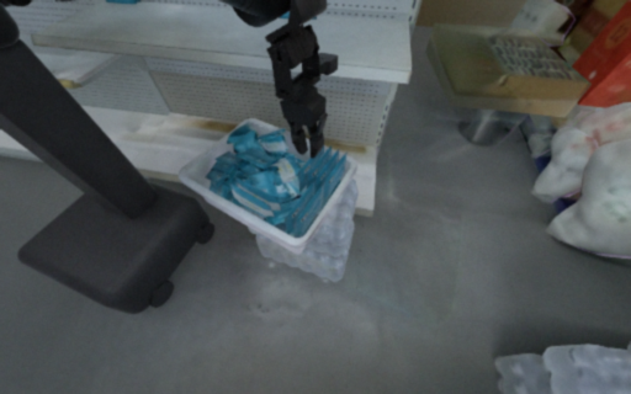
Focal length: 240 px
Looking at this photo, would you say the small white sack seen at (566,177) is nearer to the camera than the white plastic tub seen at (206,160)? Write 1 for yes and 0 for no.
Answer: 0
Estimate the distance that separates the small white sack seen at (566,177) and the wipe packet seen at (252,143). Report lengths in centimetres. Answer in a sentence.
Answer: My estimate is 144.8 centimetres.
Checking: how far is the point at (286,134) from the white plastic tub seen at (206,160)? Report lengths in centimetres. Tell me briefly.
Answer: Estimated: 25.2 centimetres.
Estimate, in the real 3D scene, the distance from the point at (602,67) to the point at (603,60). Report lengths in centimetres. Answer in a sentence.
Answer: They're about 2.8 centimetres apart.
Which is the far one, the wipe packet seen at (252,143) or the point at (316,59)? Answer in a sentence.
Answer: The wipe packet seen at (252,143) is farther.
